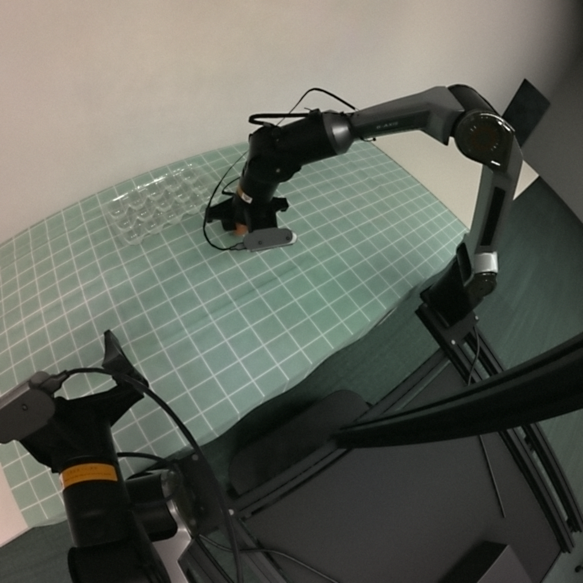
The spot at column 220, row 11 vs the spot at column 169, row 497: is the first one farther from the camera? Yes
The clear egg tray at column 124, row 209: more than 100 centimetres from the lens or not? No
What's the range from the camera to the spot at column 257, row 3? 42.7 centimetres
